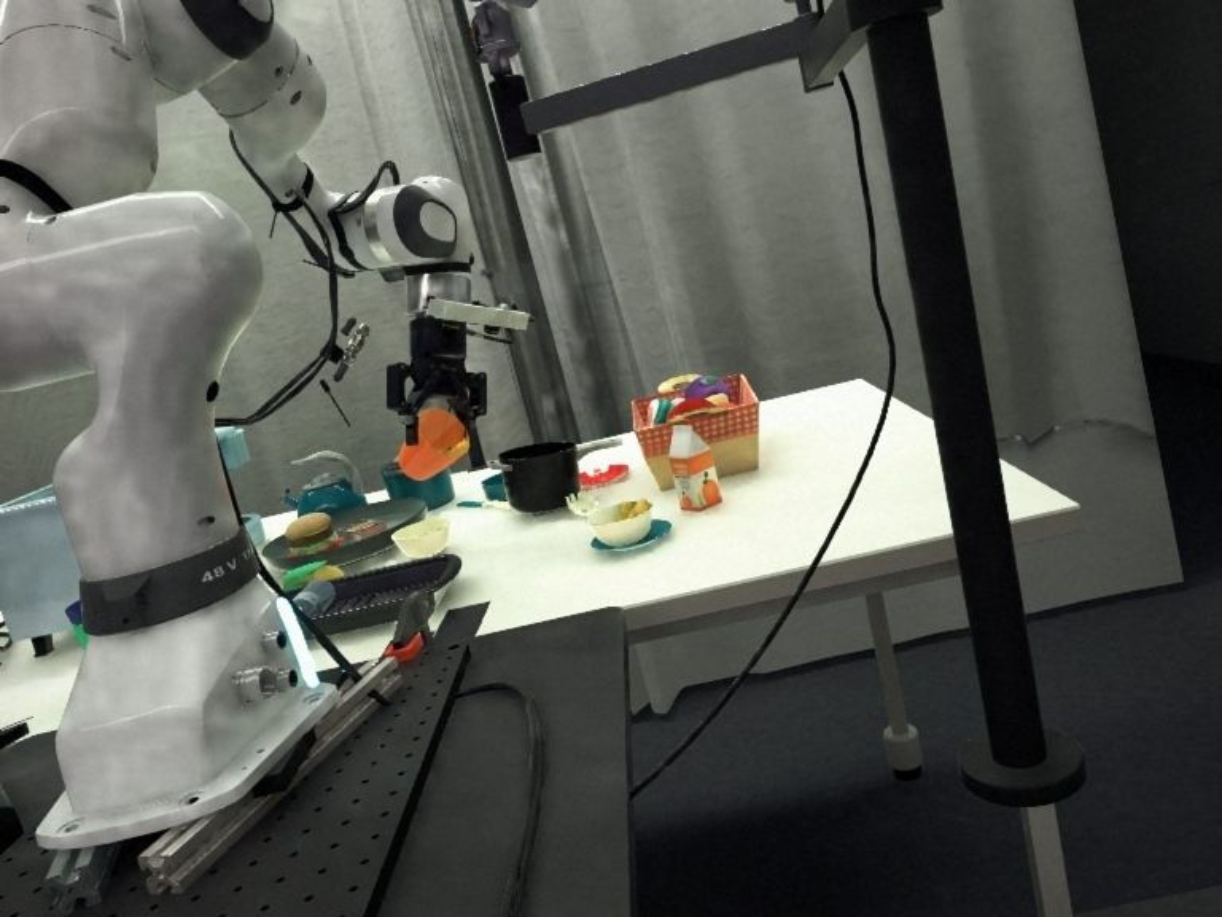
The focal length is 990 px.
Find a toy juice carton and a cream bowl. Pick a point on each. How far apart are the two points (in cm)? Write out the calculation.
Toy juice carton: pixel (696, 454), depth ≈ 123.2 cm
Cream bowl: pixel (427, 537), depth ≈ 131.3 cm
Gap across the image ≈ 36.7 cm
Depth gap = 131.3 - 123.2 = 8.1 cm
Total distance = √(gap across the image² + depth gap²) = √(36.7² + 8.1²) = 37.6 cm
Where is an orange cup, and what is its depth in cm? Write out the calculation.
Position in the image: (420, 467)
Edge pixels: (416, 480), (452, 415)
Span in the image = √((452 - 416)² + (480 - 415)²) = 74 px
Real span ≈ 9.9 cm
Distance = focal length · real span / span in the image = 990 · 9.9 / 74 = 132.4 cm
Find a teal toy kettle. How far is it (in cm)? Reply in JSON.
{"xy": [354, 494], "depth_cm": 165.5}
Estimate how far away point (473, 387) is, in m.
1.35
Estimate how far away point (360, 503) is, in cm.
165.7
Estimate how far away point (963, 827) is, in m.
1.75
